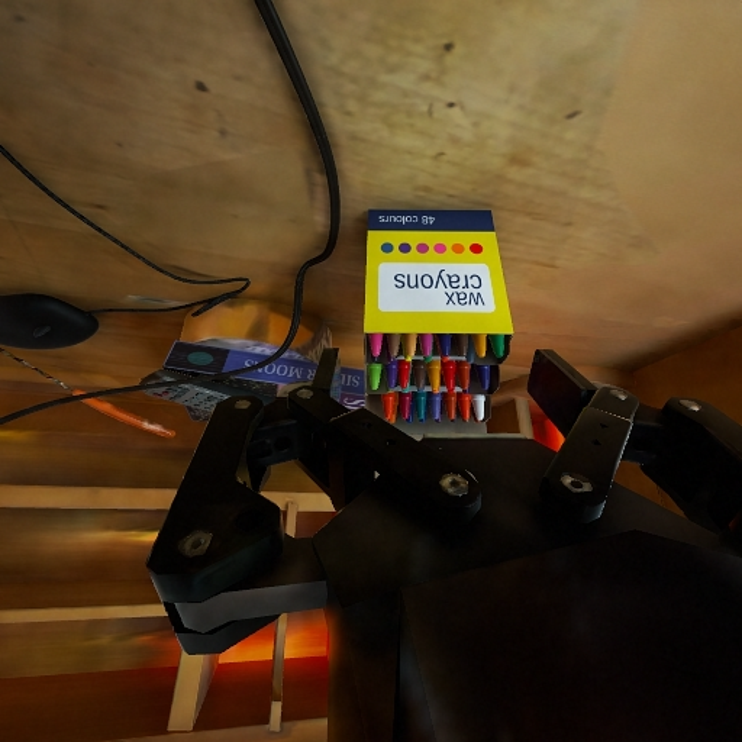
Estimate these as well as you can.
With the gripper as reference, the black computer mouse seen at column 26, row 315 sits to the left.
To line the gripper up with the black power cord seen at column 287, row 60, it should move 6.0 cm left and 11.5 cm up.
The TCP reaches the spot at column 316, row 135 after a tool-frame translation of 5.3 cm left, 9.3 cm up and 3.6 cm forward.
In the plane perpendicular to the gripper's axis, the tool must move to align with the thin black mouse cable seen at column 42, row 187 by 20.3 cm left and 7.2 cm up.
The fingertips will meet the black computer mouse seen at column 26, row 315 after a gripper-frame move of 29.8 cm left, 1.7 cm down and 11.7 cm forward.
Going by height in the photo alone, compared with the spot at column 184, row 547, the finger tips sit higher.
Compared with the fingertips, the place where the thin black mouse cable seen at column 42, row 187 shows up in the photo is higher.
